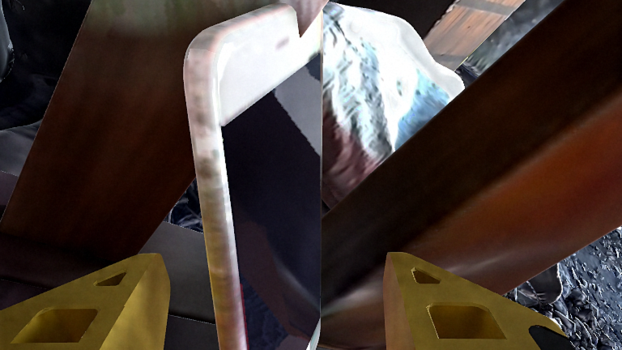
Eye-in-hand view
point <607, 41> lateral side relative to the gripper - Right.
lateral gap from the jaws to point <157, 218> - Left: 4 centimetres.
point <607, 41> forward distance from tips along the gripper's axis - 5 centimetres.
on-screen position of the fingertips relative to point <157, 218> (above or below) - Below.
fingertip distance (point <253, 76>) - 4 centimetres.
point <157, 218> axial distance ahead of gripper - 4 centimetres.
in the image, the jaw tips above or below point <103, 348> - Above.
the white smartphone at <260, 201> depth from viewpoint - 10 centimetres.
